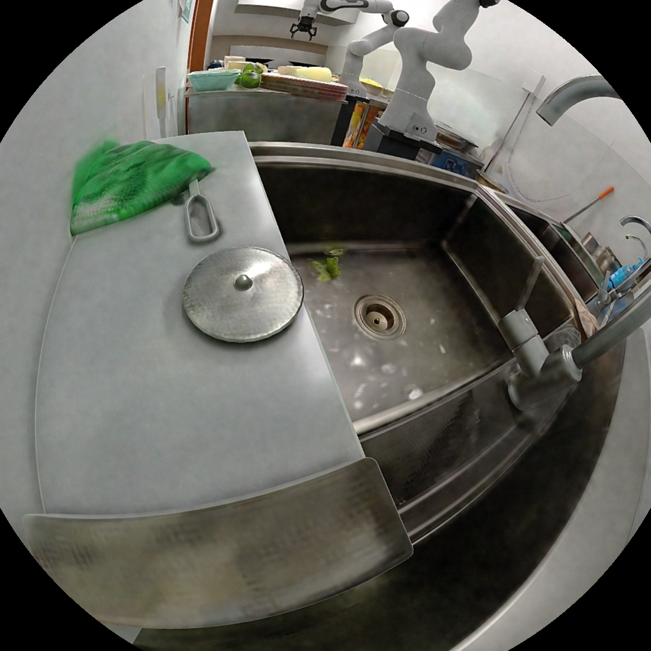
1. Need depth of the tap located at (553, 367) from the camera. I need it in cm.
17.6 centimeters
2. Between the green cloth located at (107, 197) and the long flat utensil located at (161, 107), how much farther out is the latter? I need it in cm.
16.6 centimeters
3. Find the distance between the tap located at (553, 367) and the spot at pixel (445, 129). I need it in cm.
190.4 centimeters
